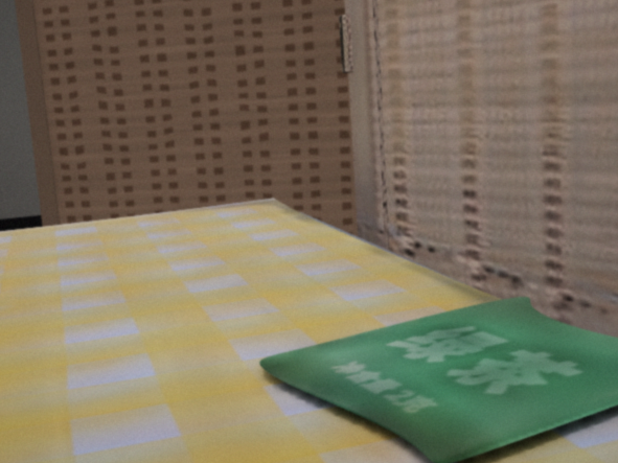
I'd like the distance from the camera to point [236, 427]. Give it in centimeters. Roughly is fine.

around 23 cm

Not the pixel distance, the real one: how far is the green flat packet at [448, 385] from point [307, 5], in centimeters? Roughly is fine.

around 92 cm

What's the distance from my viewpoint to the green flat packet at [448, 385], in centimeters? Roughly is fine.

around 24 cm

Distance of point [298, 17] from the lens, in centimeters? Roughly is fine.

around 110 cm

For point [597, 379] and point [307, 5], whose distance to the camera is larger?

point [307, 5]

